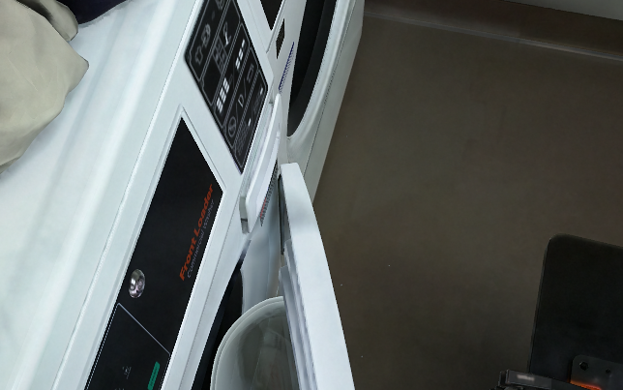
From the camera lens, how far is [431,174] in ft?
6.176

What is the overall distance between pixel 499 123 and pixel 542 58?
0.213 meters

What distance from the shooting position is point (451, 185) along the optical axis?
1.871 m

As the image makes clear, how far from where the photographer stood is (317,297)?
2.995 feet

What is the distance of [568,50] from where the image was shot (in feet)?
6.658

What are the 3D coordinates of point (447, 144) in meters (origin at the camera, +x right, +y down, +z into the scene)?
(0.304, -0.113, 1.916)

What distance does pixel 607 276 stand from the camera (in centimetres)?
96.8

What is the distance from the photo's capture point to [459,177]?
6.167 ft

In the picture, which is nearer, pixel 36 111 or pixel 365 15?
pixel 36 111

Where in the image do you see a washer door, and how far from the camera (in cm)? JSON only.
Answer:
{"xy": [302, 385], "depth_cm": 87.8}

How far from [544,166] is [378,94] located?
40.6 centimetres

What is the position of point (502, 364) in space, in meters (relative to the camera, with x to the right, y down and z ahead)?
(0.379, 0.336, 1.696)

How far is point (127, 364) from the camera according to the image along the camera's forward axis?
659 mm

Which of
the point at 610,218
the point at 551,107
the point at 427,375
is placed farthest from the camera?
the point at 551,107

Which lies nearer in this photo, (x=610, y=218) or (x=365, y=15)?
(x=610, y=218)

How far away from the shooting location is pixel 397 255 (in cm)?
179.7

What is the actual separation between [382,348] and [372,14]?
2.718ft

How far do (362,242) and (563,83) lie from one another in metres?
0.624
